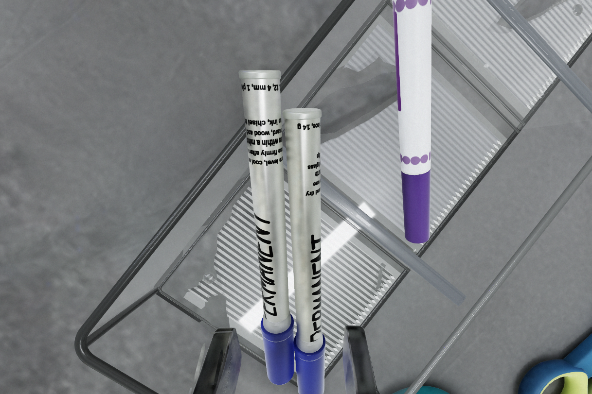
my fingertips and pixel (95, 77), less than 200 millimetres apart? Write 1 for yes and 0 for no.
1
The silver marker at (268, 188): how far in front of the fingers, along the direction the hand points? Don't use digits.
twenty-eight millimetres
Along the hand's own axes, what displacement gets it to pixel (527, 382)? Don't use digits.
right one hundred fifty-seven millimetres, down one hundred three millimetres and forward thirty-six millimetres
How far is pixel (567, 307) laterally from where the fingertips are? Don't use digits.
right one hundred ninety-one millimetres
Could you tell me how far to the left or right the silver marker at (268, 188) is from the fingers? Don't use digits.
left nine millimetres
